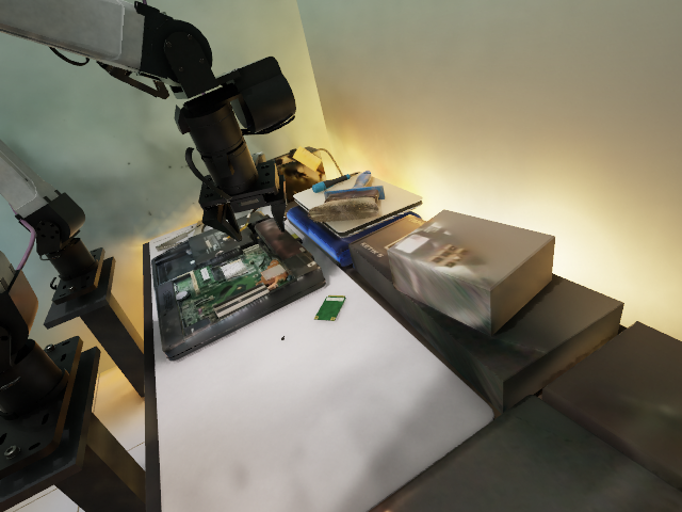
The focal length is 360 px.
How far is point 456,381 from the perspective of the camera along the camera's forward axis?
1.165 ft

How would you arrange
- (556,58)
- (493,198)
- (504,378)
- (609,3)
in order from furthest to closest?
(493,198)
(556,58)
(609,3)
(504,378)

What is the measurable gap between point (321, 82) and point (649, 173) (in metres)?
0.732

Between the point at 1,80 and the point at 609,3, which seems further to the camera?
the point at 1,80

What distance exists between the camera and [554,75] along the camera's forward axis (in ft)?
1.270

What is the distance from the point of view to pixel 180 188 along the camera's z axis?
0.878 meters

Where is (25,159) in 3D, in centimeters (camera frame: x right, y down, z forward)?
(-64.0, -19.5, 73.3)

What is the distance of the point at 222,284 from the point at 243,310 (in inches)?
4.44

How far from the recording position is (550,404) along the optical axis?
1.040 feet

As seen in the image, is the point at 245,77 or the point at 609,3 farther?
the point at 245,77

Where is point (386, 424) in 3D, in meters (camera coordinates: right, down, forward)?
(0.042, 0.154, 0.333)

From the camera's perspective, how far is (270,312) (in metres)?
0.510

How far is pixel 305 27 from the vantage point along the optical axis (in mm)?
848

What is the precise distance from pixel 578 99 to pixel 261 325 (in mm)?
456

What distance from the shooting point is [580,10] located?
1.122ft

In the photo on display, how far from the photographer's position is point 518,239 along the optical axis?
367 mm

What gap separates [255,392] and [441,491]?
0.703 feet
